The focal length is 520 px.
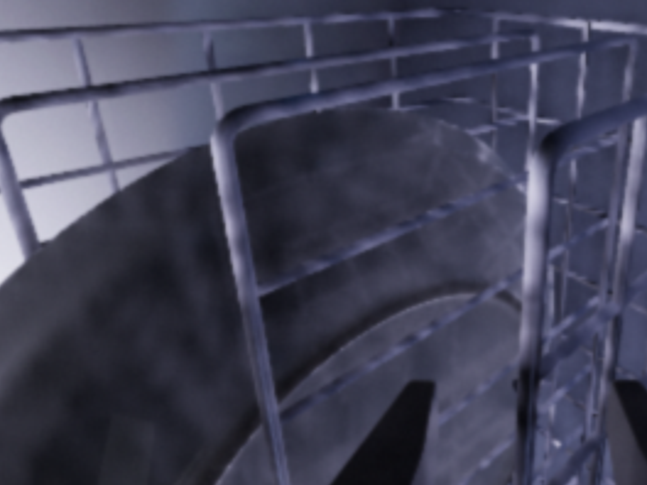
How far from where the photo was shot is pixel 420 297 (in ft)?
0.377

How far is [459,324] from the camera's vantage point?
13.0 cm

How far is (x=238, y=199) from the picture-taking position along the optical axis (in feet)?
0.259

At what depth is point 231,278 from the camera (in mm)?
105

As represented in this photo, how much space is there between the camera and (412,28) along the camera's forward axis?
214mm

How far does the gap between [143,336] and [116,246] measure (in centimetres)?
1.6

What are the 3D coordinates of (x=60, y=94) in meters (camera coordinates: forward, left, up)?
(0.104, 0.041, 0.026)

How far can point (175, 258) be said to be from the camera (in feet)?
0.340

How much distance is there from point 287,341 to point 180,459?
24 mm

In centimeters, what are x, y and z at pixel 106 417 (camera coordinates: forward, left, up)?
(10.3, 3.1, -2.7)

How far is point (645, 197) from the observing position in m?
0.140

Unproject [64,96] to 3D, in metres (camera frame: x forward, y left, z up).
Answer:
(0.104, 0.041, 0.026)

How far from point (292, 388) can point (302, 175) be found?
40mm

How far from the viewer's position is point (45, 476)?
0.104 meters

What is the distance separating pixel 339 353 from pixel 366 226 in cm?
2.6

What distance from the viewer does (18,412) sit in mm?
103
